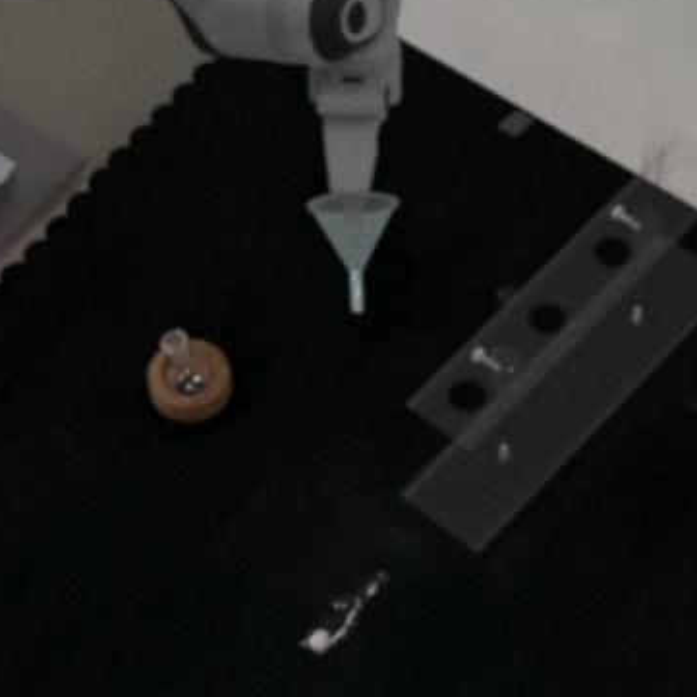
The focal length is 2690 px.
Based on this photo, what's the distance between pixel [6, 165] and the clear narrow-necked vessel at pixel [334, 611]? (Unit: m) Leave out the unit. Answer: 0.62
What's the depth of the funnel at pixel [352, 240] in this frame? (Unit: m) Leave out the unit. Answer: 2.67
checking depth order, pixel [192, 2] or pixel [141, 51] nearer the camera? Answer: pixel [192, 2]
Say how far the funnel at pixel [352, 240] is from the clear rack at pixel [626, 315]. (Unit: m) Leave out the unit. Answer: 0.28
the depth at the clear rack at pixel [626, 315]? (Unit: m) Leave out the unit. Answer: 2.68
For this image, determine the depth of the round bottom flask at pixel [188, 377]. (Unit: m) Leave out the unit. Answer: 2.61
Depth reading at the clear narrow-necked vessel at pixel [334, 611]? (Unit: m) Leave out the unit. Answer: 2.52
